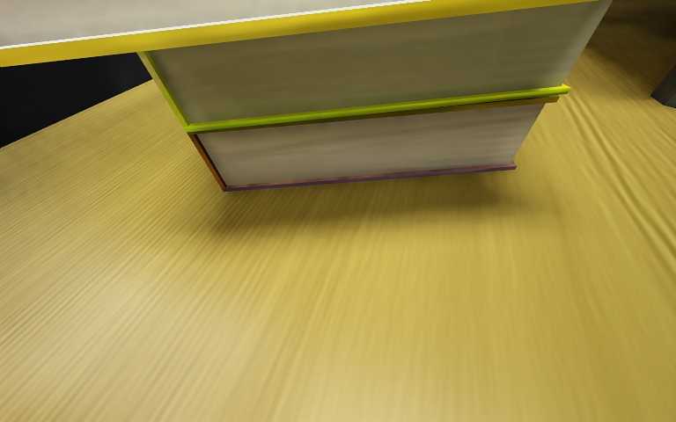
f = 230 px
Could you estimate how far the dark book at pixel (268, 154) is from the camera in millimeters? 121
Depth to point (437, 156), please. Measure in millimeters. 125
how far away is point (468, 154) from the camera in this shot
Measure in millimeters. 124
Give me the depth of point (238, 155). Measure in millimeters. 121
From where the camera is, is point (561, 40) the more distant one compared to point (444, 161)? no
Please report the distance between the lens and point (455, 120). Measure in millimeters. 109
